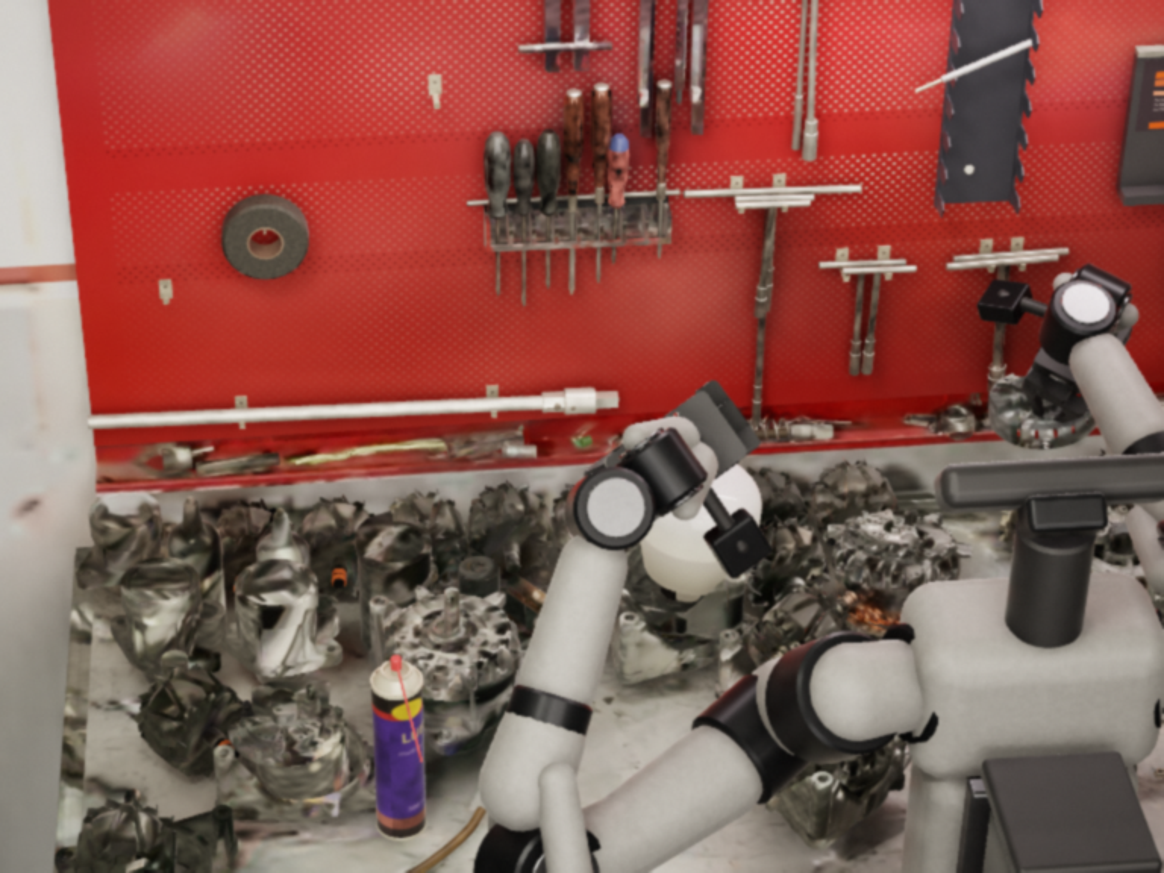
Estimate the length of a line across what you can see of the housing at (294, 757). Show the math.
True size ≈ 13.7 cm
Endpoints: (294, 680), (294, 822)
Apparent size = 822 - 680 = 142 px
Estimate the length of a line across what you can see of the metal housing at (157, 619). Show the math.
True size ≈ 12.0 cm
Endpoints: (110, 629), (224, 607)
Apparent size = √((224 - 110)² + (629 - 607)²) = 116 px
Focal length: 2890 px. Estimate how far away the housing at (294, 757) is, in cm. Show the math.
Depth = focal length × true size / apparent size = 2890 × 13.7 / 142 = 278.8 cm
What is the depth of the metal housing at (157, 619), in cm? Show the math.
Depth = focal length × true size / apparent size = 2890 × 12.0 / 116 = 299.0 cm
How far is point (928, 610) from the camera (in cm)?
223.2
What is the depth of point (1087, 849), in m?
2.127
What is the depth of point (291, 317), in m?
2.913
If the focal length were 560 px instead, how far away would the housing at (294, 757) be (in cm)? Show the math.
Depth = focal length × true size / apparent size = 560 × 13.7 / 142 = 54.0 cm
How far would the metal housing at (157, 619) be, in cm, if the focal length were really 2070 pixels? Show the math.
Depth = focal length × true size / apparent size = 2070 × 12.0 / 116 = 214.1 cm
